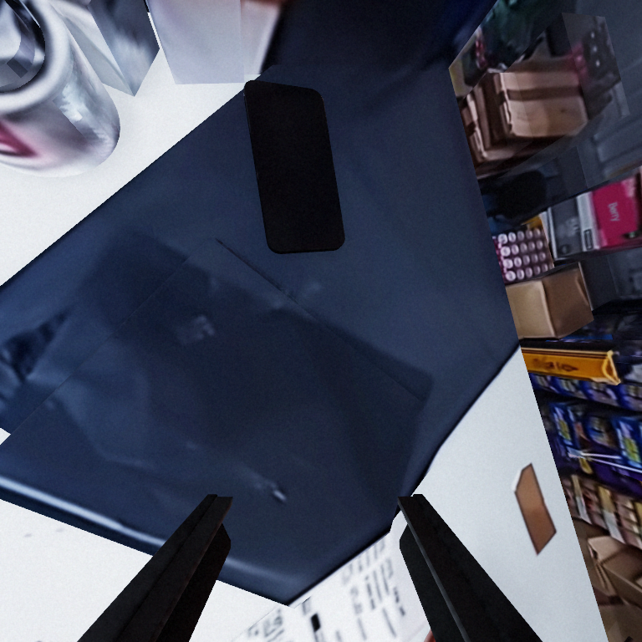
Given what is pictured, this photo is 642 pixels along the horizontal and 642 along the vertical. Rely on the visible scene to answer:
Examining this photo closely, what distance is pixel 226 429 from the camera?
0.601ft

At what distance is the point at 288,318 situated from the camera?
0.202 metres

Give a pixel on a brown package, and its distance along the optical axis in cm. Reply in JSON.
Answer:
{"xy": [568, 106], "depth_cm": 88.0}

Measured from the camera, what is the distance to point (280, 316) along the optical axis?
200 millimetres

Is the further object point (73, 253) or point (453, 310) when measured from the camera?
point (453, 310)

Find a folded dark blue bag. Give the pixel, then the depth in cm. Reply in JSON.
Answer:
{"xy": [98, 450], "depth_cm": 15.9}

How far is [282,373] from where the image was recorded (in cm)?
19.8

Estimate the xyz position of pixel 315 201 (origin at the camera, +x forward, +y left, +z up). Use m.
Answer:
(0.211, 0.005, 0.115)

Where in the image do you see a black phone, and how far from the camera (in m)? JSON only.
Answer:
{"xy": [287, 133], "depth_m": 0.206}

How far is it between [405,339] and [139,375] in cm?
24.6

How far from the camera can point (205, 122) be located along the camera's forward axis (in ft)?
0.643

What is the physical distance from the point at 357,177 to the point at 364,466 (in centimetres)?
30.0

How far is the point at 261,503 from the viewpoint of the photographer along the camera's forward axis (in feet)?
0.617

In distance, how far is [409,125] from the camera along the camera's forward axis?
25.9 cm

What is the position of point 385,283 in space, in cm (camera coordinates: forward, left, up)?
(24.0, -7.1, 4.1)

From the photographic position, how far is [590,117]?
84.5 centimetres

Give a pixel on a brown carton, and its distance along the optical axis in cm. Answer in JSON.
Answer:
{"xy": [558, 308], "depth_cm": 104.8}

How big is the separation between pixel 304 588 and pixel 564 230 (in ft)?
6.010

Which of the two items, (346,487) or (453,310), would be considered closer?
(346,487)

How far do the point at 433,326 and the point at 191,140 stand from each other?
30.3 cm
